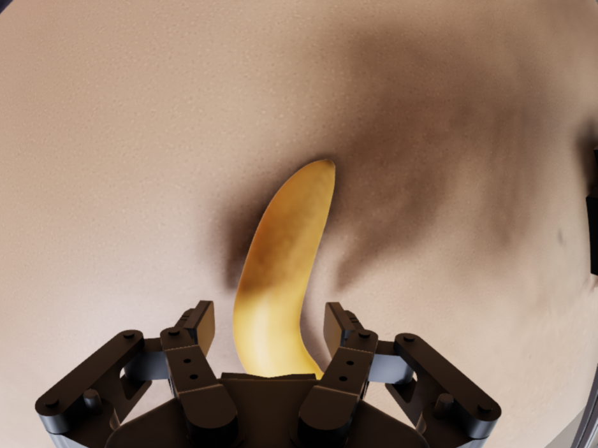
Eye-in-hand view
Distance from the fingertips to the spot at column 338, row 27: 7.5 in.
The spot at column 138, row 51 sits 7.7 in from the gripper's fingertips.
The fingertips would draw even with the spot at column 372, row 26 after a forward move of 1.1 in.
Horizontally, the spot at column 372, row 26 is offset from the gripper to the right.
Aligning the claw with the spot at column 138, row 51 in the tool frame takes 3.5 in left and 6.7 in up.
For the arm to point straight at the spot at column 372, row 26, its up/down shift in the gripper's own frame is 7.4 in up.
